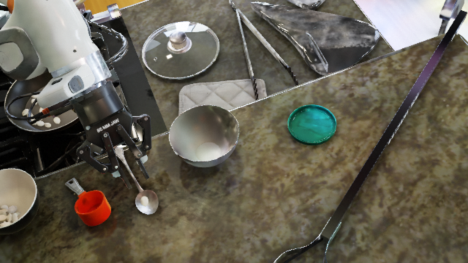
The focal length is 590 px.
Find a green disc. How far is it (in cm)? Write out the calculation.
Pixel: (311, 118)
Edge pixels: (287, 124), (336, 124)
Size in the image = 336 − 287 = 49 px
Physical size ≈ 8.9 cm
Distance from the camera = focal length × physical size / size in the image = 590 × 8.9 / 49 = 107.2 cm
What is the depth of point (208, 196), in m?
1.009
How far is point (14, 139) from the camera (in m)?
1.301
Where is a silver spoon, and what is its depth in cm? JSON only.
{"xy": [149, 210], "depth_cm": 99.1}
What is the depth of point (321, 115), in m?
1.092
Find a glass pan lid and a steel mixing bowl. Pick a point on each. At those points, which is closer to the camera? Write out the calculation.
Glass pan lid: pixel (176, 45), depth ≈ 141.0 cm
Steel mixing bowl: pixel (209, 126), depth ≈ 107.4 cm
Depths: 107.4 < 141.0
Closer: steel mixing bowl
